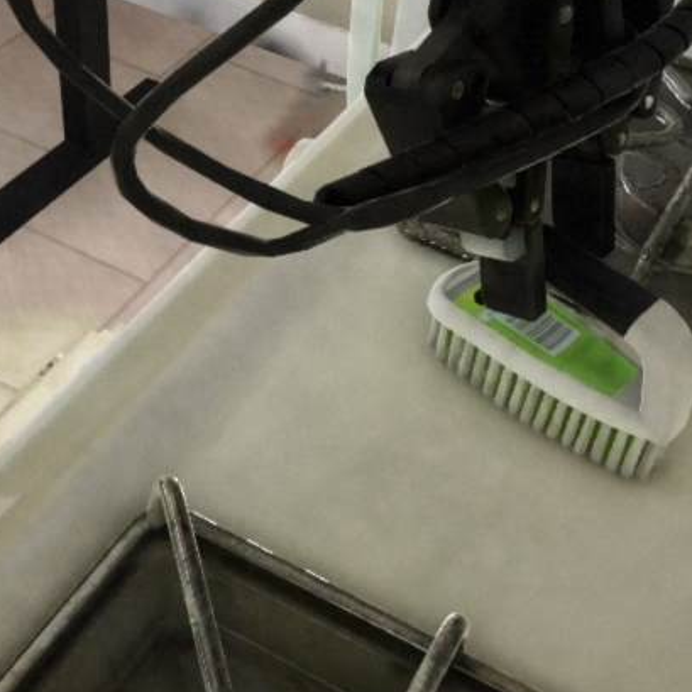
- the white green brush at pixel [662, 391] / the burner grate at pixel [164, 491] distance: 0.166 m
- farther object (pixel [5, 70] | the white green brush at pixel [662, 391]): Pixel [5, 70]
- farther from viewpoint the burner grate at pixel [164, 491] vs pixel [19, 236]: Pixel [19, 236]
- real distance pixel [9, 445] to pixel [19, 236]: 1.514 m
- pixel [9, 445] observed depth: 0.386 m
